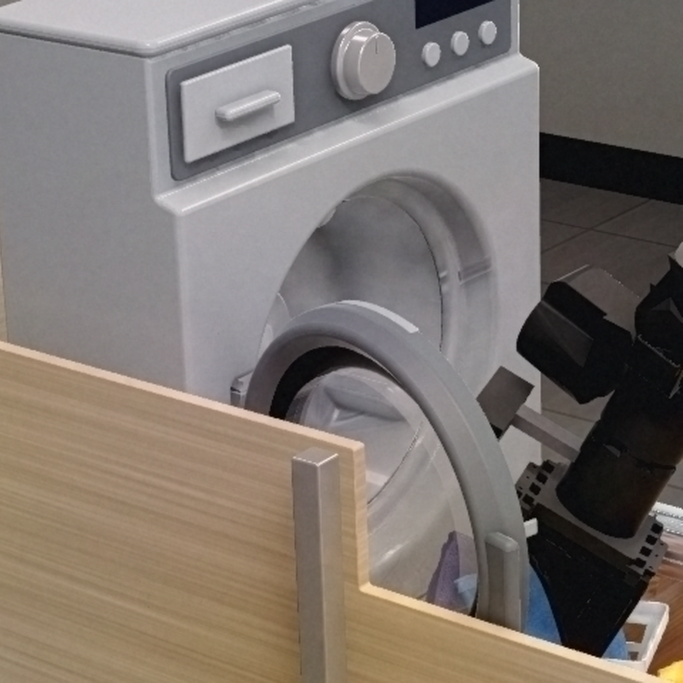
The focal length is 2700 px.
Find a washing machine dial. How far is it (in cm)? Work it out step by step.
Pixel: (366, 46)
Edges: (362, 21), (362, 98)
Size in the image = 98 − 21 = 77 px
Actual size ≈ 4.9 cm
Depth = focal length × actual size / size in the image = 2700 × 4.9 / 77 = 171.8 cm
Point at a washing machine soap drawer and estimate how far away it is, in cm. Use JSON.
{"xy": [226, 107], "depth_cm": 160.0}
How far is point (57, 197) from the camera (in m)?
1.642
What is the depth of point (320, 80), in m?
1.680
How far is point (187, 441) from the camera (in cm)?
157.1
